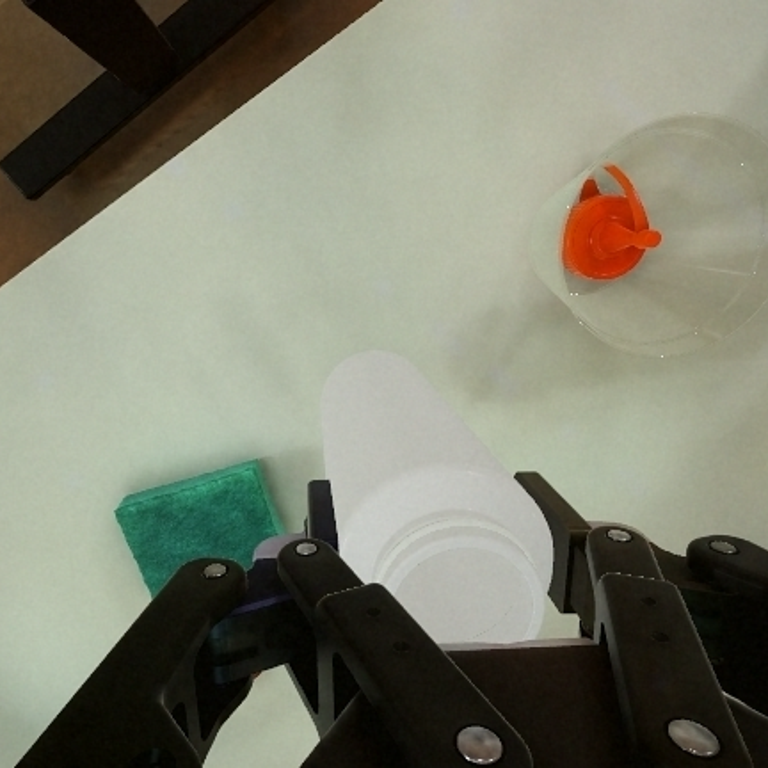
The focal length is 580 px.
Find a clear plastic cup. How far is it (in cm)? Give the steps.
Location: (733, 176)
Opposite edges: (603, 151), (751, 321)
Apparent size = sqrt((751 - 603)**2 + (321 - 151)**2) = 225 px
Actual size ~ 9.0 cm
Depth = focal length * actual size / apparent size = 580 * 9.0 / 225 = 23.2 cm
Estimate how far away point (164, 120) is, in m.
0.939
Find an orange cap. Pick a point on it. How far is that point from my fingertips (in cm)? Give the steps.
Where the fingertips would meet: pixel (419, 501), depth ~ 16.9 cm
Orange cap: pixel (608, 242), depth ~ 27.4 cm
Forward = object depth - fingertip depth = 27.4 - 16.9 = 10.5 cm
Right of the fingertips ~ 10.8 cm
Down from the fingertips ~ -10.2 cm
Total distance = sqrt(forward**2 + right**2 + down**2) = sqrt(10.5**2 + 10.8**2 + (-10.2)**2) = 18.2 cm
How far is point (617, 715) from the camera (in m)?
0.078
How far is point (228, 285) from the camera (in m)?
0.304
